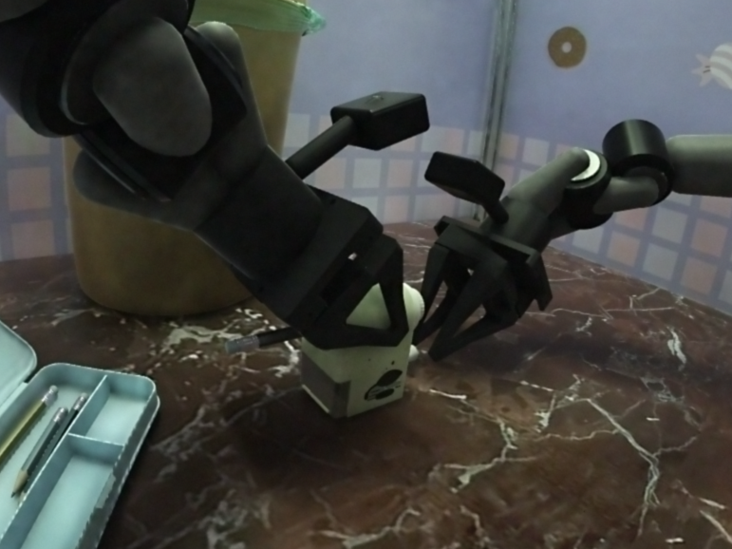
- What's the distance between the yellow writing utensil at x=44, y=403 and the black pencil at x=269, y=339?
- Approximately 15.8 centimeters.
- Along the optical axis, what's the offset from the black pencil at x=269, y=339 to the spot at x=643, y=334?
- Approximately 19.3 centimeters.
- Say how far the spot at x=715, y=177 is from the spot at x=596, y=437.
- Approximately 23.9 centimeters.
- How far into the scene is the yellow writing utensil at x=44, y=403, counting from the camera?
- Approximately 23.2 centimeters.
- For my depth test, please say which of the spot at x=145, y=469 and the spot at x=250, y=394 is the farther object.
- The spot at x=250, y=394.
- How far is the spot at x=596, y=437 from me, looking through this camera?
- Approximately 27.9 centimeters.
